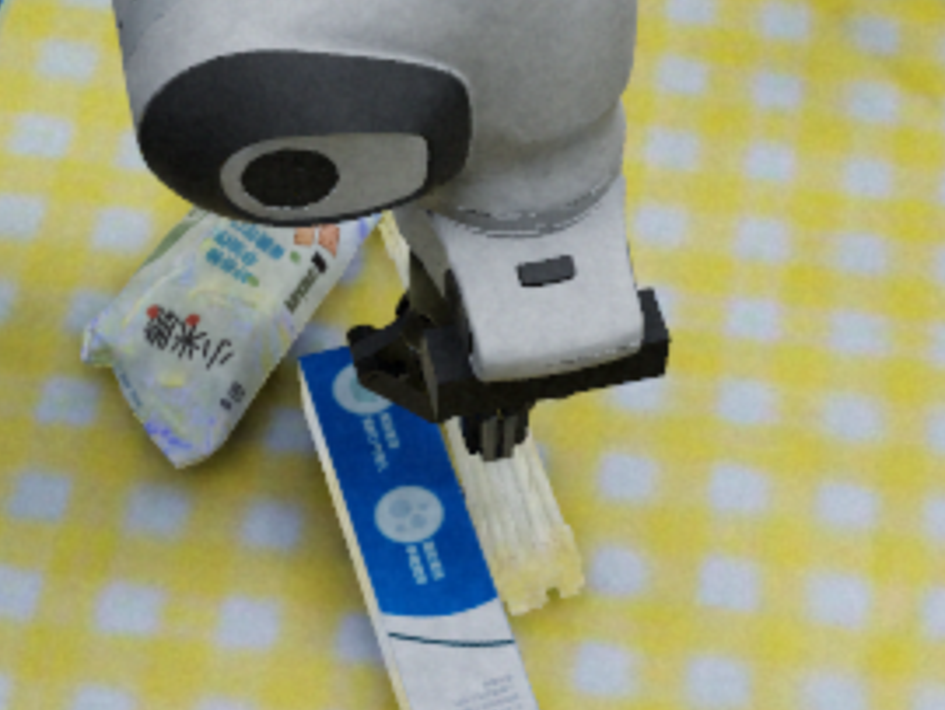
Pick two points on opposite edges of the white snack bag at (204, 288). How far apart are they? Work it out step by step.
Real size: about 8.4 cm
Opposite edges: (151, 251), (286, 346)
Size in pixels = sqrt((286 - 151)^2 + (346 - 251)^2) = 165 px
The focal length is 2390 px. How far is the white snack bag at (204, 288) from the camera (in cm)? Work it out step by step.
Distance = focal length * real size / size in pixels = 2390 * 8.4 / 165 = 121.7 cm
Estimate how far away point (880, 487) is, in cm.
118.0
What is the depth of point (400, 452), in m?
1.105
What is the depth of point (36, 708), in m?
1.054
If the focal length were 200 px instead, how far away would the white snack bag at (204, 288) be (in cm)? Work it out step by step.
Distance = focal length * real size / size in pixels = 200 * 8.4 / 165 = 10.2 cm
